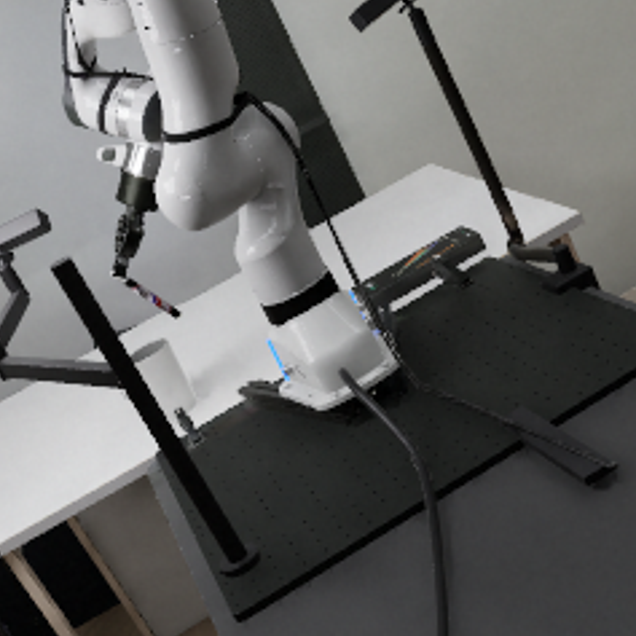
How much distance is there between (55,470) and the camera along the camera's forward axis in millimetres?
2140

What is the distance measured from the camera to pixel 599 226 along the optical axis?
3.269m

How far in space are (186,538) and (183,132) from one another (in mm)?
541

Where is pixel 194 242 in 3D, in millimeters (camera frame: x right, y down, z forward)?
(-316, -192, 3024)

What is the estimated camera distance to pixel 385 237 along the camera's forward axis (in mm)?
2474

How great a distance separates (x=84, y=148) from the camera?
9.545 ft

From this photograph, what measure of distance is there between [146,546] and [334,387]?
136.3 centimetres

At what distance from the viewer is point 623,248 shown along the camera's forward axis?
3.302m

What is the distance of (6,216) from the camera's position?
2.906 meters

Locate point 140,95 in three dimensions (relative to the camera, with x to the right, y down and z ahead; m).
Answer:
(-0.280, -0.352, 1.882)

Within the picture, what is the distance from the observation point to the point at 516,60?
310.3 centimetres

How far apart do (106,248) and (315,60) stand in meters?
0.710

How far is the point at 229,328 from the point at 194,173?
2.926 feet

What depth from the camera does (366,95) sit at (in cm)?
303.6

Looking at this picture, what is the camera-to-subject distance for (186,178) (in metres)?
1.542

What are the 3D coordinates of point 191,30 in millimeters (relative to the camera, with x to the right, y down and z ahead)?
(-160, -364, 1510)
